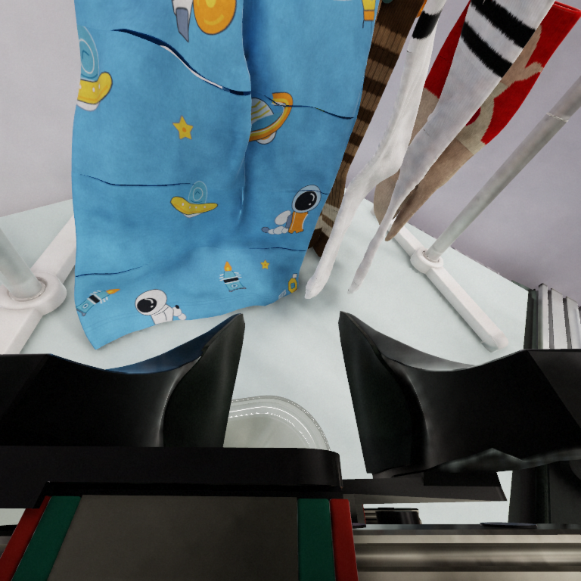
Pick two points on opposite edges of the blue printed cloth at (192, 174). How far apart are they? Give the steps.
True size ≈ 22.6 cm
Endpoints: (71, 174), (336, 174)
Apparent size = 336 - 71 = 265 px
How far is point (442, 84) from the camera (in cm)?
25.1
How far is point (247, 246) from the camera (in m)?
0.314
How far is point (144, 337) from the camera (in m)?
0.285
